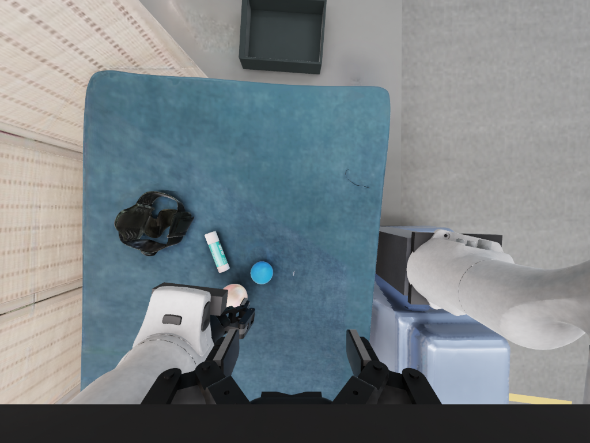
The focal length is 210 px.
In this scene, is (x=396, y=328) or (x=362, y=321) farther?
(x=396, y=328)

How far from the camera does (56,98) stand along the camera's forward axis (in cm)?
52.0

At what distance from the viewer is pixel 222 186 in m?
0.505

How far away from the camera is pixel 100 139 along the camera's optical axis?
50.1cm

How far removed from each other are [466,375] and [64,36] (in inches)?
43.57

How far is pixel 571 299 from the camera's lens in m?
0.218

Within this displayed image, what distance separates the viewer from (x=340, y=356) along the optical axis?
1.720ft

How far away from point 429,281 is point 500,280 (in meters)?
0.142

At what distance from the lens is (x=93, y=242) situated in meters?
0.513

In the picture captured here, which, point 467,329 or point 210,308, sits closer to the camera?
point 210,308

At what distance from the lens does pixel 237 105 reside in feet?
1.628

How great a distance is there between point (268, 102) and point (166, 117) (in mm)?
241

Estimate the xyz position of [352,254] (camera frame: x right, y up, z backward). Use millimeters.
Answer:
(138, -79, -512)

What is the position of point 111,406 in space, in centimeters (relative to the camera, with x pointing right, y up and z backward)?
(-2.6, -2.6, -3.0)

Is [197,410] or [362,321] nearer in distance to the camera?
[197,410]

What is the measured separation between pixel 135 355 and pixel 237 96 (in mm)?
508

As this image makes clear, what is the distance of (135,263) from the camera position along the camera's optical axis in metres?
0.515
